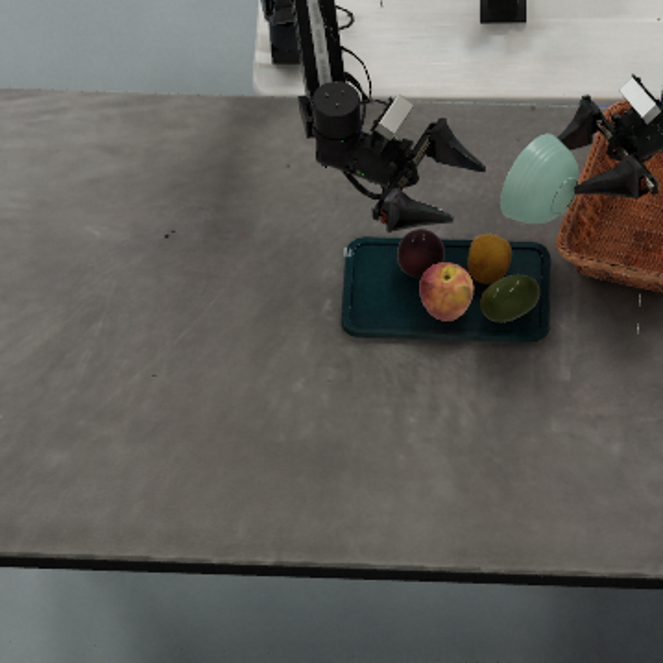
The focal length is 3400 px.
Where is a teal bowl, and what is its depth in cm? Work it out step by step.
Pixel: (525, 185)
Opposite edges: (507, 217), (571, 153)
Apparent size = √((571 - 507)² + (217 - 153)²) = 91 px
Real size ≈ 11.6 cm
Distance from the camera = focal length × real size / apparent size = 3400 × 11.6 / 91 = 433.4 cm
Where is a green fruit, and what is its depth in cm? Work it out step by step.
Pixel: (497, 298)
Opposite edges: (484, 315), (535, 281)
Apparent size = √((535 - 484)² + (315 - 281)²) = 61 px
Real size ≈ 8.2 cm
Distance from the camera = focal length × real size / apparent size = 3400 × 8.2 / 61 = 457.0 cm
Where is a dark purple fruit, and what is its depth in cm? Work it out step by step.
Pixel: (416, 252)
Opposite edges: (400, 265), (439, 236)
Apparent size = √((439 - 400)² + (265 - 236)²) = 49 px
Real size ≈ 6.3 cm
Distance from the camera = focal length × real size / apparent size = 3400 × 6.3 / 49 = 437.1 cm
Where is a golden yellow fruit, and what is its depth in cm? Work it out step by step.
Pixel: (488, 263)
Opposite edges: (467, 259), (511, 259)
Apparent size = 511 - 467 = 44 px
Real size ≈ 5.8 cm
Distance from the camera = focal length × real size / apparent size = 3400 × 5.8 / 44 = 448.2 cm
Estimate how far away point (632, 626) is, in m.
5.020
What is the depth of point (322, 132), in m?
4.329
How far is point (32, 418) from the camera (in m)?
4.334
